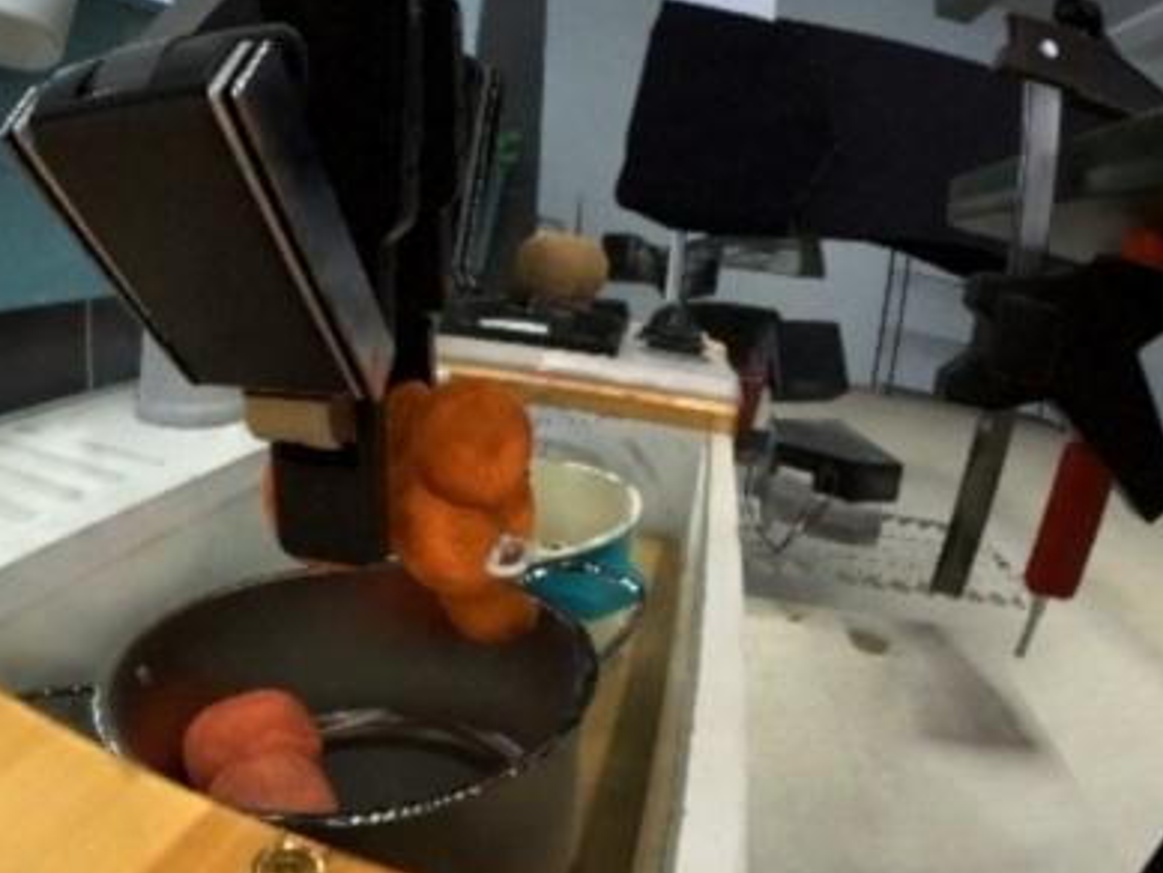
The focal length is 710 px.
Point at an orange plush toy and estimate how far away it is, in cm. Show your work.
Pixel: (435, 533)
Edge pixels: (389, 511), (535, 508)
Size in the image = √((535 − 389)² + (511 − 508)²) = 146 px
Actual size ≈ 2.9 cm
Distance = focal length × actual size ÷ size in the image = 710 × 2.9 ÷ 146 = 14.1 cm
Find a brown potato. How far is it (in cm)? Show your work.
Pixel: (539, 255)
Edge pixels: (514, 267), (606, 267)
Size in the image = 606 − 514 = 92 px
Actual size ≈ 7.7 cm
Distance = focal length × actual size ÷ size in the image = 710 × 7.7 ÷ 92 = 59.4 cm
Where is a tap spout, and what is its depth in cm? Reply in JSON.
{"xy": [16, 25], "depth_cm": 13.3}
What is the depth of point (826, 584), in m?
1.533
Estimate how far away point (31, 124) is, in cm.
6.2
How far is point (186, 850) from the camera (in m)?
0.075
